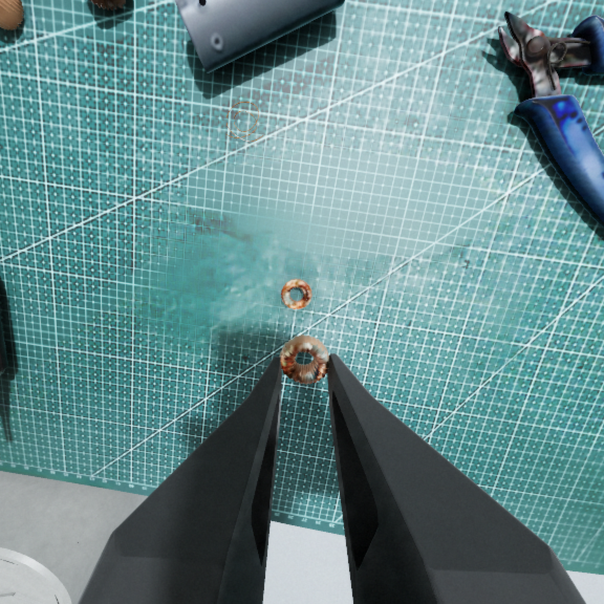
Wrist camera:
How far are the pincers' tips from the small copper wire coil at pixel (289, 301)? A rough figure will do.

about 4 centimetres

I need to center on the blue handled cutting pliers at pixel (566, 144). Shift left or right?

right

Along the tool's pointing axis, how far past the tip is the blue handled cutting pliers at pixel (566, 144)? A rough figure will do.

about 6 centimetres

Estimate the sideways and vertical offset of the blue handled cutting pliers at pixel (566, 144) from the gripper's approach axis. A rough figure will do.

12 centimetres to the right, 8 centimetres up

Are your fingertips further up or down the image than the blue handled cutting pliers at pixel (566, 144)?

down

